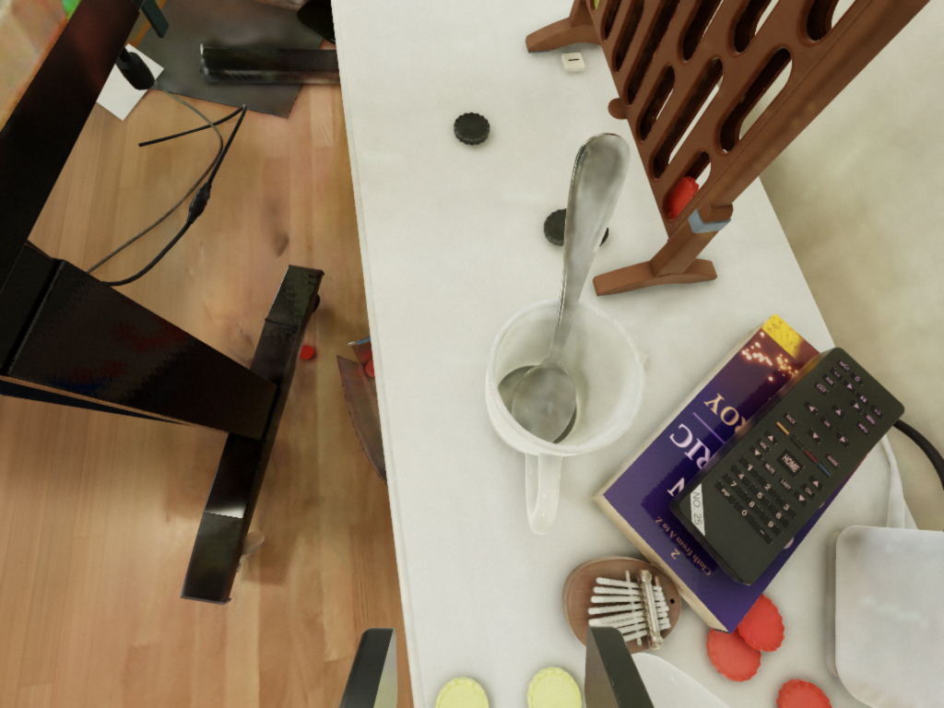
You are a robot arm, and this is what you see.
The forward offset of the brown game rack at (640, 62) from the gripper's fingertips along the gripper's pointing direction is 25.8 cm.
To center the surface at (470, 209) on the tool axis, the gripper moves 0.6 cm left and 16.0 cm up.
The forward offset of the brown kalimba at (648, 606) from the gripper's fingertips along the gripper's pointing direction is 14.2 cm.
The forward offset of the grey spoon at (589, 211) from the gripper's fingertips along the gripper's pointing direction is 11.0 cm.
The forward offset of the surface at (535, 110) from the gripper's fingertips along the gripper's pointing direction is 33.2 cm.
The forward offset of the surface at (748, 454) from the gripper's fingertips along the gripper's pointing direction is 15.4 cm.
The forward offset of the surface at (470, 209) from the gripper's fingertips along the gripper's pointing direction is 28.3 cm.
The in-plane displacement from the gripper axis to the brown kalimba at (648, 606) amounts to 10.1 cm right and 9.6 cm down.
